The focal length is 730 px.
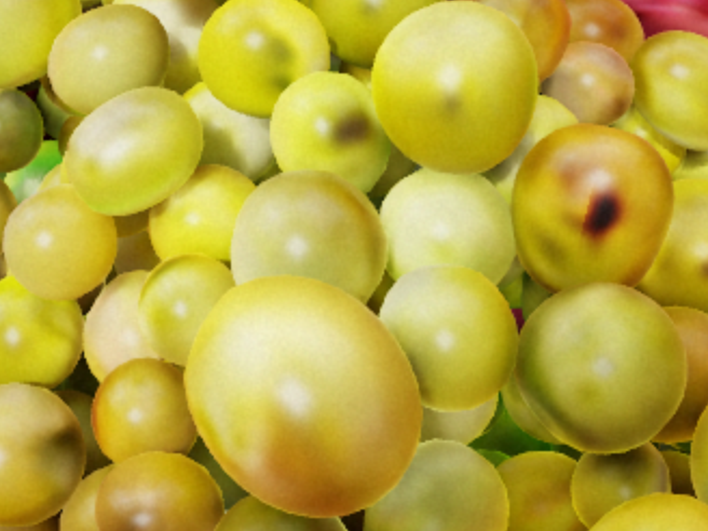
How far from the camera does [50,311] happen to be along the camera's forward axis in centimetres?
19.0

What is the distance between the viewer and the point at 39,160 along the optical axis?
0.276 meters

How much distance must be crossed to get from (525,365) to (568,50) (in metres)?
0.106

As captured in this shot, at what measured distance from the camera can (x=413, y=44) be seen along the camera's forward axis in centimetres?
16.4

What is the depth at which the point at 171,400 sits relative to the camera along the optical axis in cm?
17.4

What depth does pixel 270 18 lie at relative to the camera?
0.189 metres

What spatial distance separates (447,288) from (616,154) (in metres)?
0.053

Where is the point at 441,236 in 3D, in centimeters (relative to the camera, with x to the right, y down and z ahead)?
(2.1, -0.7, 17.8)

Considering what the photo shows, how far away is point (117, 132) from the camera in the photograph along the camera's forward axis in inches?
6.74

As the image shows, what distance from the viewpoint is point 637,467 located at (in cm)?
16.2

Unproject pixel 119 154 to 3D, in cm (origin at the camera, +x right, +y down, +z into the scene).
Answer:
(-5.7, -2.8, 17.1)

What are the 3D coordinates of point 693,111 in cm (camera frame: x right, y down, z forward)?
(10.6, -5.2, 21.2)

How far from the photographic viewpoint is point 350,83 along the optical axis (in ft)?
0.613

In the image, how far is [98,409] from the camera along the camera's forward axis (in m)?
0.173
